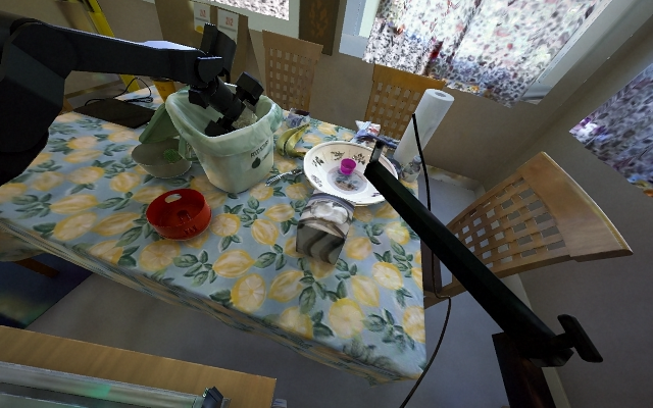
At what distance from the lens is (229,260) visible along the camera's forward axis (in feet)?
1.557

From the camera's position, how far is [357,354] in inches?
15.46

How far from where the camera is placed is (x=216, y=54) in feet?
1.252

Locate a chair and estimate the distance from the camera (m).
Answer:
[570,208], 0.572 m

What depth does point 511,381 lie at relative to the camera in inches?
6.84

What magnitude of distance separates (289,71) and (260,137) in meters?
1.184

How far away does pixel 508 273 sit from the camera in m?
0.625

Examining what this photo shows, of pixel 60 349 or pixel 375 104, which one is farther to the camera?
pixel 375 104

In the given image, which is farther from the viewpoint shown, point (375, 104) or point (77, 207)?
point (375, 104)

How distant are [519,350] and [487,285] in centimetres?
5.8

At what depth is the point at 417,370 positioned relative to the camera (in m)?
0.390

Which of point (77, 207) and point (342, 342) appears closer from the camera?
point (342, 342)

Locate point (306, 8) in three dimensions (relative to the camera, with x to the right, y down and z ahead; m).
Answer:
(-0.148, -1.457, 1.466)

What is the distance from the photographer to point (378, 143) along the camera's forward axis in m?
0.270

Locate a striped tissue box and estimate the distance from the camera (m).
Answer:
(331, 243), 0.437 m

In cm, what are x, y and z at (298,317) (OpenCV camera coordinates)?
(-6.0, 24.2, 41.9)

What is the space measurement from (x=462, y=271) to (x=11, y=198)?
3.207 feet

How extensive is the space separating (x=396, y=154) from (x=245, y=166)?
2.057ft

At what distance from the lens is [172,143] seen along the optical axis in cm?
64.8
